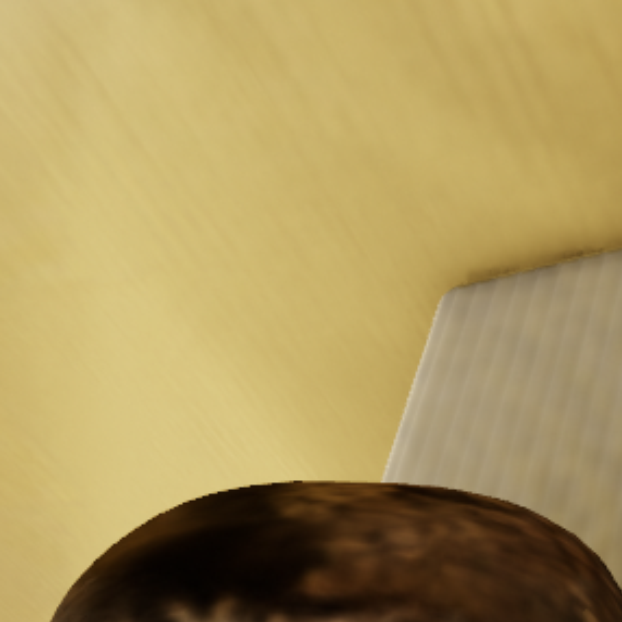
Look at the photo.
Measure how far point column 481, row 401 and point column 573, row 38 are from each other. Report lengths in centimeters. 9.0
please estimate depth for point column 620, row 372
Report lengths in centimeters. 37.5
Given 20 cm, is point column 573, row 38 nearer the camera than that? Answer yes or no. No.
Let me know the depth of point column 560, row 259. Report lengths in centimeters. 42.4
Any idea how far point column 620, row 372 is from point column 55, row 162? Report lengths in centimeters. 16.8
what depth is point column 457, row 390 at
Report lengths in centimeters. 40.3
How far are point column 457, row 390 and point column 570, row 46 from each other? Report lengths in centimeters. 8.9
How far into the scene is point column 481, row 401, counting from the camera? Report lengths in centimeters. 39.4
